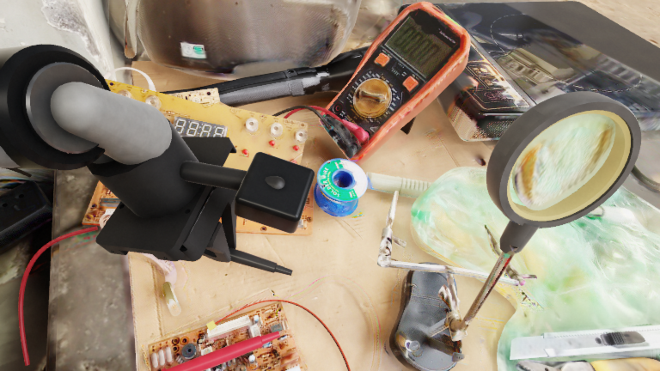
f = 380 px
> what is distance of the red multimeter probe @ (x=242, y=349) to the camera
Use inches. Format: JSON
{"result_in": 12.2}
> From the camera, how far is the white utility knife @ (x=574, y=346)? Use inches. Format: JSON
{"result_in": 14.2}
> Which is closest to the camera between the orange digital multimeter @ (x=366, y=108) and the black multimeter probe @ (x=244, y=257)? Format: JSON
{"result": "black multimeter probe"}
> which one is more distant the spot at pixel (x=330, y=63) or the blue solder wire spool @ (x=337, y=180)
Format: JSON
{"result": "spot at pixel (x=330, y=63)"}
